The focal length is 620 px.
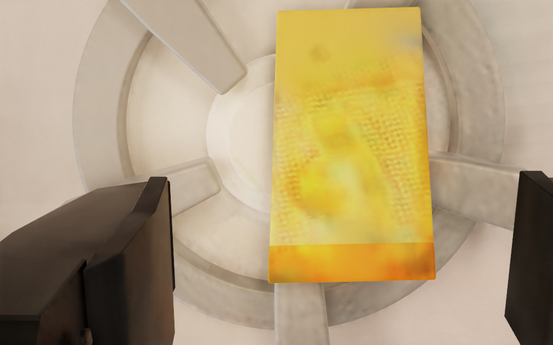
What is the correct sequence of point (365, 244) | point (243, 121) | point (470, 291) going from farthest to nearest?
point (470, 291) → point (243, 121) → point (365, 244)

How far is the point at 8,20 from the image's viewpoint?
18.7 centimetres

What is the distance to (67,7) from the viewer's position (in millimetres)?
185

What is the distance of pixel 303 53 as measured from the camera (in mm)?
158

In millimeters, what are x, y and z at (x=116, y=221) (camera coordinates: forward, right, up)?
(76, -19, -6)

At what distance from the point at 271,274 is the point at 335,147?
3.6cm

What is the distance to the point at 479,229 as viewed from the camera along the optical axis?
0.665 ft

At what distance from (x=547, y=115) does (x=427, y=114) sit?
0.123 feet

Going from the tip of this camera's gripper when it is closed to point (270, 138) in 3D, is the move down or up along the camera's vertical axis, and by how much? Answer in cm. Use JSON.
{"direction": "up", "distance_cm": 2.2}

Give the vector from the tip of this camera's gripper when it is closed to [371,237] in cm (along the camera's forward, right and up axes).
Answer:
(5.3, 1.3, -0.4)

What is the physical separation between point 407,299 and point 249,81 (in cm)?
9.2

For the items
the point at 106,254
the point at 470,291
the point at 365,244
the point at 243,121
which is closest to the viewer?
the point at 106,254

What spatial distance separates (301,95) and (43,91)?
0.09 meters

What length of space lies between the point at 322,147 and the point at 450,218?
0.06 m

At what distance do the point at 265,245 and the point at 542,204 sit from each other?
0.408 ft

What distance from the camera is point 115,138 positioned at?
187 mm

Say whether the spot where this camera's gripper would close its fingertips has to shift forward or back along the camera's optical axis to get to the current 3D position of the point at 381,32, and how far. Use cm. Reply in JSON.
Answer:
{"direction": "forward", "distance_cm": 6.0}

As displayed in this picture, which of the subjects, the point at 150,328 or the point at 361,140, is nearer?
the point at 150,328

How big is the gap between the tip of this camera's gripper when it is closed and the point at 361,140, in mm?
61

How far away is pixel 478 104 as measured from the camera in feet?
0.60

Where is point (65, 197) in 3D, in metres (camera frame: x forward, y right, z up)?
(0.201, -0.069, -0.008)

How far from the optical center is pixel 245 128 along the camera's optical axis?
18.1 cm

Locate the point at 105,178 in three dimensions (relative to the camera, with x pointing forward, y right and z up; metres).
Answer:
(0.190, -0.053, -0.002)

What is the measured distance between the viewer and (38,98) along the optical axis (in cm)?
19.3

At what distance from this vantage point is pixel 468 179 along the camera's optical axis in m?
0.17

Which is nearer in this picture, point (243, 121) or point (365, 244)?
point (365, 244)
